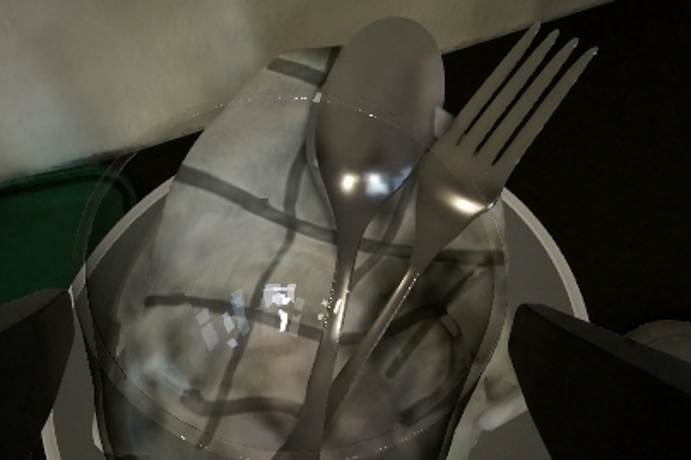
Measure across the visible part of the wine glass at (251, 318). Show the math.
Physical span ~ 6.4 cm
Opposite edges: (75, 240), (463, 412)
Apparent span = sqrt((463 - 75)**2 + (412 - 240)**2) = 424 px
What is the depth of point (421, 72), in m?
0.162
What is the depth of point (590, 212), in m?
0.296
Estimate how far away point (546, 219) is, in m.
0.295
